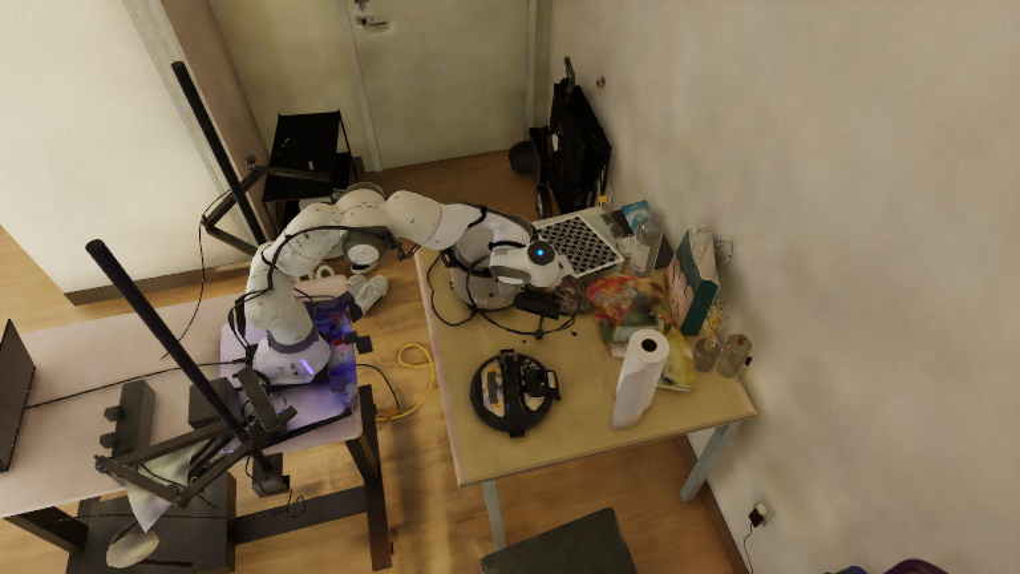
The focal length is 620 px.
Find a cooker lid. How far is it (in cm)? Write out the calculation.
Location: (527, 396)
Endpoints: (485, 425), (538, 360)
Size in pixels = √((538 − 485)² + (425 − 360)²) = 84 px
True size ≈ 25.5 cm
Distance = focal length × true size / size in pixels = 620 × 25.5 / 84 = 188.2 cm
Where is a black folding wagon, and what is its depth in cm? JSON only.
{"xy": [571, 170], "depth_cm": 286.7}
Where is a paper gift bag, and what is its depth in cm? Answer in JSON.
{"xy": [684, 291], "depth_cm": 191.6}
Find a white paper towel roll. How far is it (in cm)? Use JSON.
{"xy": [642, 375], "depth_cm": 160.6}
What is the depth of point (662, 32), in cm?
200.7
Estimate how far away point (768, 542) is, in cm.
195.7
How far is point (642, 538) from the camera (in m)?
2.330
